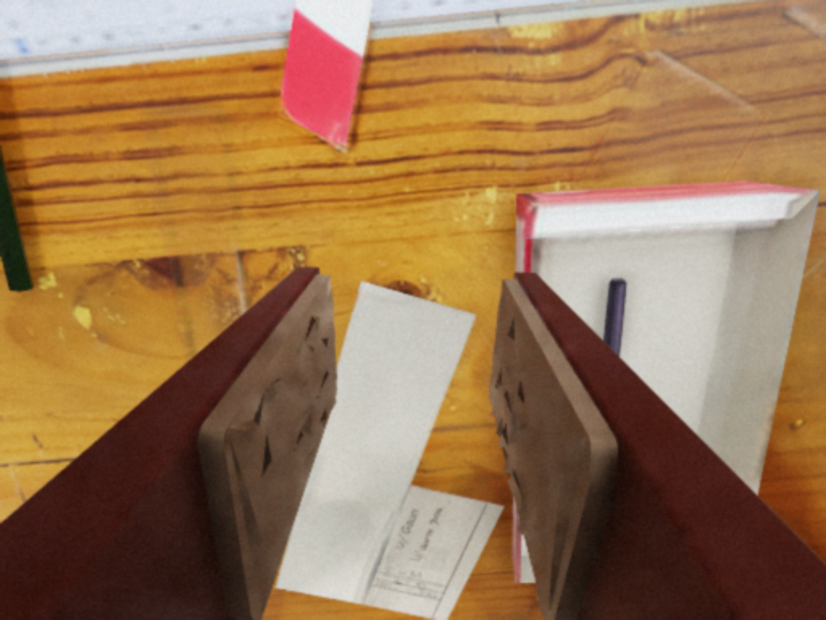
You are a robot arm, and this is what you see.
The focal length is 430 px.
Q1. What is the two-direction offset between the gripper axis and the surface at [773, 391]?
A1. right 15.0 cm / down 6.9 cm

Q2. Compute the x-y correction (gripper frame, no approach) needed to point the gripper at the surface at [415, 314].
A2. left 0.2 cm / down 3.8 cm

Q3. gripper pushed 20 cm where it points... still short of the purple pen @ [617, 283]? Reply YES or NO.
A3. NO

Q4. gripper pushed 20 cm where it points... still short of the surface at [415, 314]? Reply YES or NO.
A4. NO

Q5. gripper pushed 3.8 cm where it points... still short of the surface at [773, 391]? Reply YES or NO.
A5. YES

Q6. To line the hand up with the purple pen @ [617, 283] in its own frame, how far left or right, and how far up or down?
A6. right 7.8 cm / down 2.3 cm

